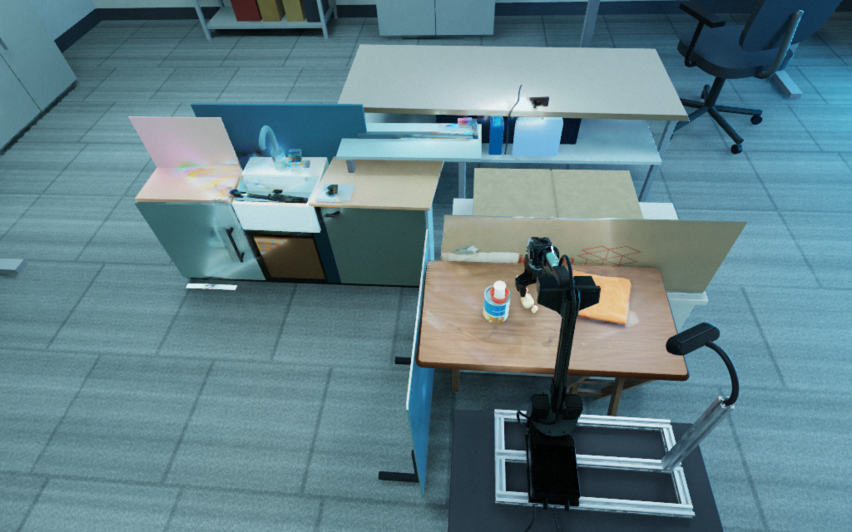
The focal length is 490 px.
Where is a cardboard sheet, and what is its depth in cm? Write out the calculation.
Location: (640, 245)
Edges: (441, 249), (726, 256)
Size in pixels = √((726 − 441)² + (256 − 249)²) = 285 px
Real size ≈ 75.7 cm
Depth = focal length × real size ÷ size in pixels = 490 × 75.7 ÷ 285 = 130.2 cm
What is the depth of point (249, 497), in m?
1.654
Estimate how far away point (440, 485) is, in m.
1.651
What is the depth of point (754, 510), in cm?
155.8
